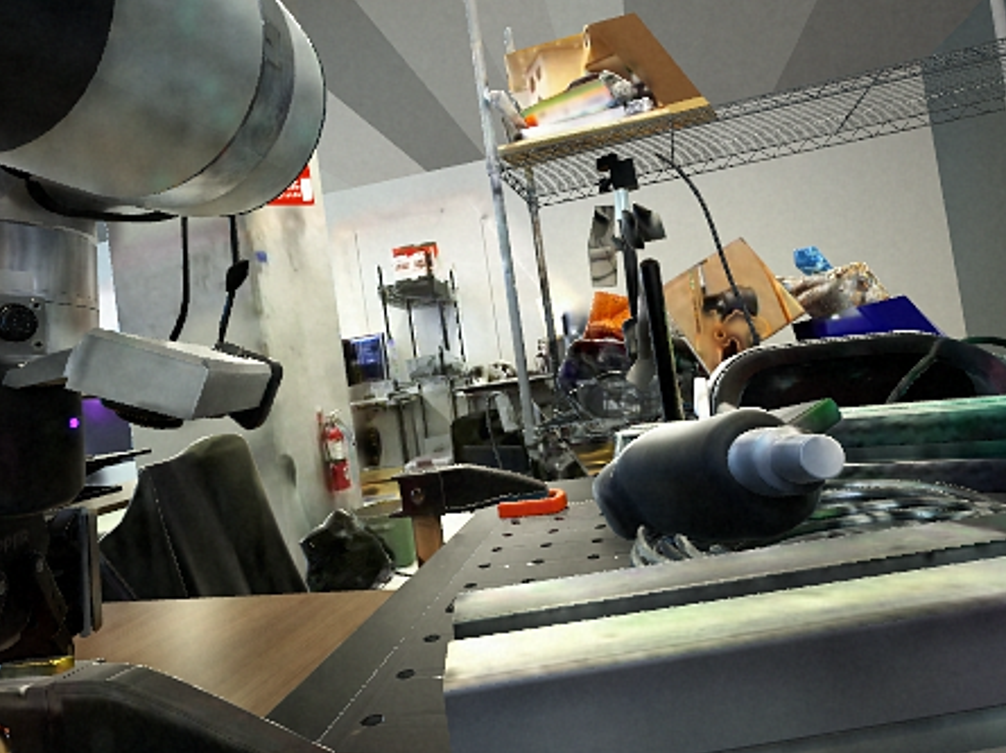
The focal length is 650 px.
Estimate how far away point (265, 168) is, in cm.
23.3
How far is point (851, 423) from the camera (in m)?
0.325
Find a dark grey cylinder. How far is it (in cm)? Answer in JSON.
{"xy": [658, 480], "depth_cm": 25.5}
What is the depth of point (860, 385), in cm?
41.7
